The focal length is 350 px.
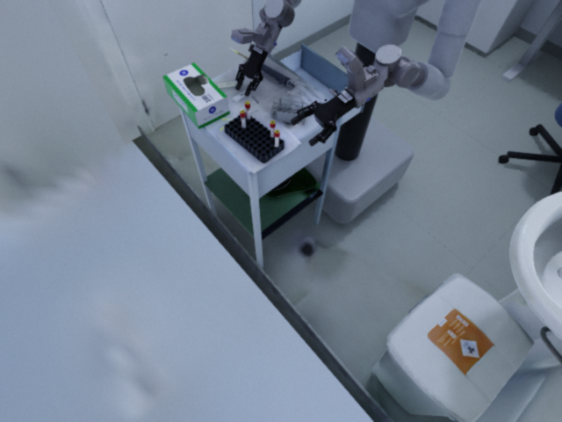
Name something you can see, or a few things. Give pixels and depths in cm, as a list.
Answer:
- white bin (458, 368): 105.1 cm
- glove box (198, 104): 107.8 cm
- grey wire rack (281, 113): 111.2 cm
- dark grey pipette (286, 80): 120.6 cm
- black tube rack (262, 146): 105.7 cm
- white sheet (241, 151): 107.7 cm

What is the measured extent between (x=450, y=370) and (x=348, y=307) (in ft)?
2.01

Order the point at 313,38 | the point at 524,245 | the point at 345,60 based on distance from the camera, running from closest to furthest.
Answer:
1. the point at 345,60
2. the point at 524,245
3. the point at 313,38

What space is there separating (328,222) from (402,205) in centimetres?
42.3

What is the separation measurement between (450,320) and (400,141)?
98.3 cm

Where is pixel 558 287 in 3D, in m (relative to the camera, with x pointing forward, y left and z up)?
(0.977, -0.767, -0.210)

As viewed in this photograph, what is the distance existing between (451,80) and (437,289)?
184.2 cm

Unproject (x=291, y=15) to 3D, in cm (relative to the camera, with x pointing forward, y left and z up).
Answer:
(108.9, -3.1, 60.1)

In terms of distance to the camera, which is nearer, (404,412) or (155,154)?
(404,412)

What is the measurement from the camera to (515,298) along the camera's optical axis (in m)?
1.15

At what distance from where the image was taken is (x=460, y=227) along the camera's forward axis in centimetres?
185.5

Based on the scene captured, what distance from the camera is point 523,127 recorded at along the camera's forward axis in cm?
223.4

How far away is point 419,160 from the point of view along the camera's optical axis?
208.1cm

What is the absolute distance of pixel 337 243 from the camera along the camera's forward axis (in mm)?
1796

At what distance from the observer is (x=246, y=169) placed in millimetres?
1045

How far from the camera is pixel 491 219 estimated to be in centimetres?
188.3

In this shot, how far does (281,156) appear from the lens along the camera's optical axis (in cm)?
106.9

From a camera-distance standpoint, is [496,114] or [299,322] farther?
[496,114]
